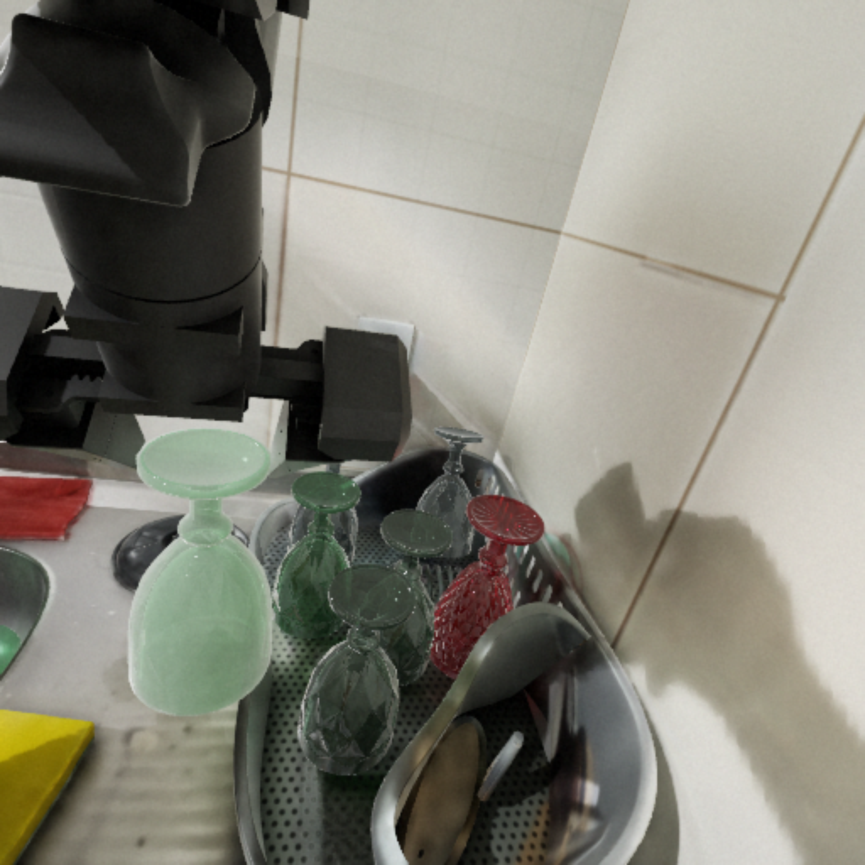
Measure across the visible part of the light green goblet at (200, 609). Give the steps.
Actual size ≈ 16.5 cm
Opposite edges: (200, 427), (200, 714)
Size in the image = 714 - 427 = 287 px
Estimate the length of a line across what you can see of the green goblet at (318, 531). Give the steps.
Actual size ≈ 16.6 cm
Opposite edges: (304, 638), (326, 471)
Size in the image = √((326 - 304)² + (638 - 471)²) = 168 px
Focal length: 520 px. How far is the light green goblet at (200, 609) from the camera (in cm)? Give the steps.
Distance = focal length · actual size / size in the image = 520 · 16.5 / 287 = 29.9 cm
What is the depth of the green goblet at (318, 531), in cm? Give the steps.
Distance = focal length · actual size / size in the image = 520 · 16.6 / 168 = 51.4 cm
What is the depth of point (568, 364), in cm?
57.3
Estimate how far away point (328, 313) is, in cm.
63.6
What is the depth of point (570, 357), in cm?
57.1
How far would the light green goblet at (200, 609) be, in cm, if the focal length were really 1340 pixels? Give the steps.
Distance = focal length · actual size / size in the image = 1340 · 16.5 / 287 = 77.0 cm
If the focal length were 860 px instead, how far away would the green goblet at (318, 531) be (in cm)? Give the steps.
Distance = focal length · actual size / size in the image = 860 · 16.6 / 168 = 85.0 cm
